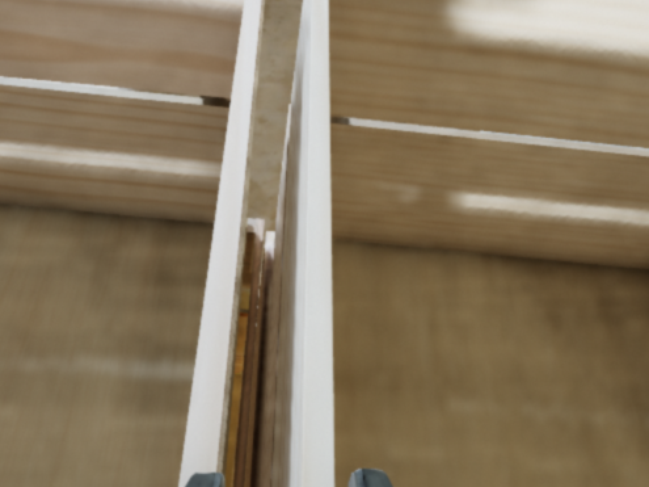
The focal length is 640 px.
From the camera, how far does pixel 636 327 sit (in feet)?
1.52

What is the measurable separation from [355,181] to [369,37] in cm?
11.0

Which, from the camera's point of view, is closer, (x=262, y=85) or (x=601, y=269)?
(x=601, y=269)

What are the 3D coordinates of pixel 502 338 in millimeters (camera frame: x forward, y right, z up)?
(440, 121, -64)

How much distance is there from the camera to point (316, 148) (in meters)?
0.20

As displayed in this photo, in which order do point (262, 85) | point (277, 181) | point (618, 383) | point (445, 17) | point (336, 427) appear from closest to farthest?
point (445, 17), point (336, 427), point (618, 383), point (277, 181), point (262, 85)

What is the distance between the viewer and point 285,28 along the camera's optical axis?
105.9cm

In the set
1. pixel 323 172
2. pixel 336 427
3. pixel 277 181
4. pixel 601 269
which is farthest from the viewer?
pixel 277 181

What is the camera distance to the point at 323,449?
139 millimetres

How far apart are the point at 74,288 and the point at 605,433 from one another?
350mm

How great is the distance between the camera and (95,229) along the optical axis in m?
0.45

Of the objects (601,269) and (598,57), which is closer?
(598,57)

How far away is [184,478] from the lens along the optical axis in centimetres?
13.4

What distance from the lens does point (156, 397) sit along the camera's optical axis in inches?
14.84

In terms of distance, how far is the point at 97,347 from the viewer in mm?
391

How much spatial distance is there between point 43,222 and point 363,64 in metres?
0.25

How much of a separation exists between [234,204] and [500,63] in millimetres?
229

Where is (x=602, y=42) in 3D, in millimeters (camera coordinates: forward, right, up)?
(345, 149, 108)

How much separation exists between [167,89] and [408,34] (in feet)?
0.47

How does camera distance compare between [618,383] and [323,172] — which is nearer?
[323,172]

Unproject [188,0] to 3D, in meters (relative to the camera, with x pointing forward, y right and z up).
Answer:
(0.330, -0.072, 0.129)

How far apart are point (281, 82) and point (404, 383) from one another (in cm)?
66.2

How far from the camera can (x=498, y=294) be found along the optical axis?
18.23 inches
